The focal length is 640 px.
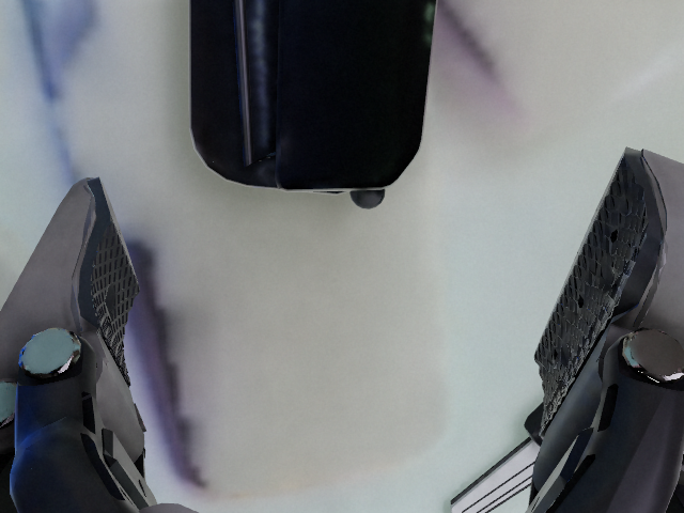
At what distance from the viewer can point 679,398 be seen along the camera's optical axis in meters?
0.076

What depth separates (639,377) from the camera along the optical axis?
0.079 metres

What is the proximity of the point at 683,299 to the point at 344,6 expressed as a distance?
0.345ft

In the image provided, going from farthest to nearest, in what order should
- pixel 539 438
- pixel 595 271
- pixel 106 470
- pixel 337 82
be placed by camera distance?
1. pixel 539 438
2. pixel 337 82
3. pixel 595 271
4. pixel 106 470

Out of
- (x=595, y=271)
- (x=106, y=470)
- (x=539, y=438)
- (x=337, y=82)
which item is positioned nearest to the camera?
(x=106, y=470)

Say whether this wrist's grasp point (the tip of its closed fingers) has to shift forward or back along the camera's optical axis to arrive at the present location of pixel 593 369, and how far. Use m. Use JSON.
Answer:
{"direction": "back", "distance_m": 0.047}

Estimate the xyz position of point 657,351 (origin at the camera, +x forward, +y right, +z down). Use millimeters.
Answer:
(80, 40, 12)

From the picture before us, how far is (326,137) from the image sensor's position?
0.161 m

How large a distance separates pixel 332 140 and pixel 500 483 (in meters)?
0.132

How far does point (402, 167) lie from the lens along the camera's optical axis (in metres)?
0.166

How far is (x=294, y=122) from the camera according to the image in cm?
15.9

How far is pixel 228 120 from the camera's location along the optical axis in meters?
0.164

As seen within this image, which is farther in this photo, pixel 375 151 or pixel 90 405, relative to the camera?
pixel 375 151

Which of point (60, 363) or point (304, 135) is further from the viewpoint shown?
point (304, 135)

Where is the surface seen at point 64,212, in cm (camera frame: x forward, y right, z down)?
(11.4, -4.9, -0.8)

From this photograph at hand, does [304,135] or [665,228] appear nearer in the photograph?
[665,228]

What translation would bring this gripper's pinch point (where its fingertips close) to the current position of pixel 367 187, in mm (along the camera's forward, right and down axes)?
(32, 5, -1)

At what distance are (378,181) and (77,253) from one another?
8.2 centimetres

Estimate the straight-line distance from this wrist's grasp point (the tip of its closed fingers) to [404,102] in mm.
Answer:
37

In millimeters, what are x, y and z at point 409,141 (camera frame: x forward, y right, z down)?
(164, 17, -29)

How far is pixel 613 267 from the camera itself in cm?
10.0

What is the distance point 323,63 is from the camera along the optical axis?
0.156 m

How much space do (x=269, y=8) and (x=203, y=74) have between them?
0.023 m

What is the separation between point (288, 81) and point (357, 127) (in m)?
0.021

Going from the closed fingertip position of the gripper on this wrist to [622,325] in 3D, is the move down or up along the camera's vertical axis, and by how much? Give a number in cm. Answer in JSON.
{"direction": "down", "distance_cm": 2.7}

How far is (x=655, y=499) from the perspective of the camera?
68mm
